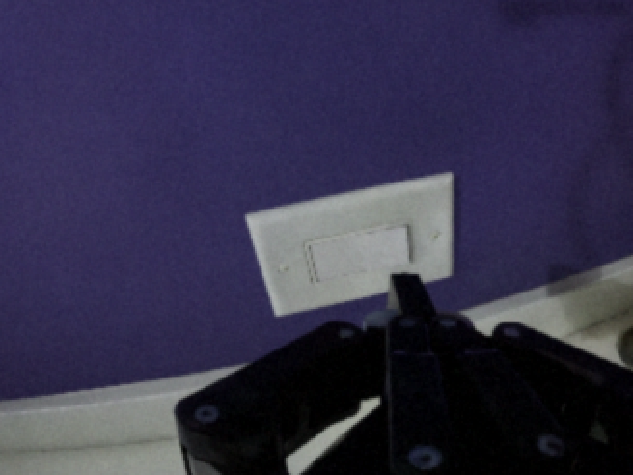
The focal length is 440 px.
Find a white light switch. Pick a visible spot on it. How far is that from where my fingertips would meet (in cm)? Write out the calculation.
Where the fingertips would meet: pixel (400, 298), depth ≈ 17.2 cm
White light switch: pixel (394, 203), depth ≈ 25.8 cm
Ahead = object depth − fingertip depth = 25.8 − 17.2 = 8.6 cm
Right of the fingertips ≈ 0.7 cm
Down from the fingertips ≈ -4.2 cm
Straight-line distance = √(ahead² + right² + down²) = √(8.6² + 0.7² + (-4.2)²) = 9.6 cm
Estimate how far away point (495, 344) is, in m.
0.120
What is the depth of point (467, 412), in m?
0.093
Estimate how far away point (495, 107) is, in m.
0.245
